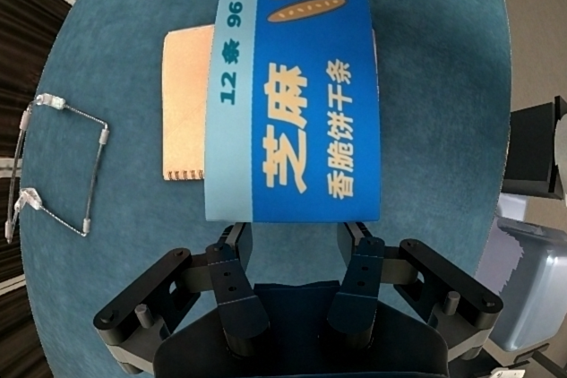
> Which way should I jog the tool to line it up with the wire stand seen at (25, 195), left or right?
Left.
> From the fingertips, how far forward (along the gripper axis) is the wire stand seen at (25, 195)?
The wire stand seen at (25, 195): 0.056 metres.
